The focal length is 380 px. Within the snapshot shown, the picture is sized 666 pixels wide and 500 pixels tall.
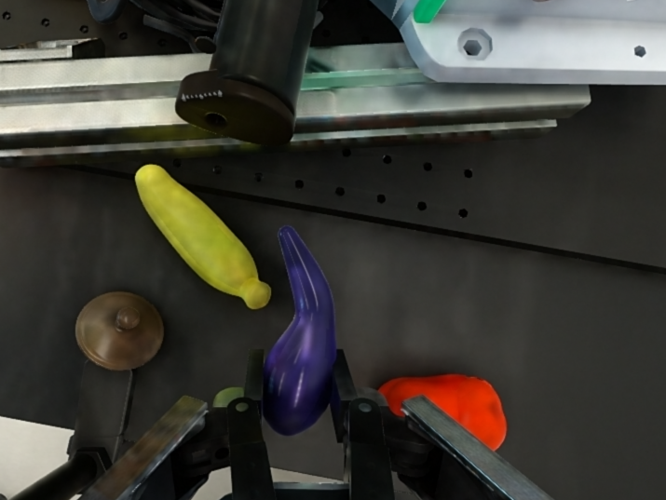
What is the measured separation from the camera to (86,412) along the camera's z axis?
7.68 inches

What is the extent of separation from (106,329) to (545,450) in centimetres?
26.7

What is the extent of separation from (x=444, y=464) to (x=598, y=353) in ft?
0.606

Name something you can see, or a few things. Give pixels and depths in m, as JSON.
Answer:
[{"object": "yellow banana", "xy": [209, 232], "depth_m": 0.206}, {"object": "purple eggplant", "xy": [304, 396], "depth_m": 0.151}]

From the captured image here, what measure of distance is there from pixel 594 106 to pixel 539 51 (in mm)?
101

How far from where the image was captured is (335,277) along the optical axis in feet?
0.797

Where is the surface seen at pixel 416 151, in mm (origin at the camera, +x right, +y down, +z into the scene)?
(48, -59, 253)

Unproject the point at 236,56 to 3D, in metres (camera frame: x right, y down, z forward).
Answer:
(-0.040, -0.076, 0.155)

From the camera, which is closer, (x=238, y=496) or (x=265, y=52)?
(x=238, y=496)

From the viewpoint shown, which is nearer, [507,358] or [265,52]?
[265,52]

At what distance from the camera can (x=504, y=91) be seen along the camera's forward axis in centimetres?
22.2

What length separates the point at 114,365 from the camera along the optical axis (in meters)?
0.186

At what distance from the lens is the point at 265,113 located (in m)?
0.163

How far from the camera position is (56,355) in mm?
206

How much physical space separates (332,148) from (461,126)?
0.075 meters

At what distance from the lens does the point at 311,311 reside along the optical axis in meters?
0.173

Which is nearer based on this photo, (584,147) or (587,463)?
(587,463)

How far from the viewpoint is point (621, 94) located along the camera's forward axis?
282 millimetres
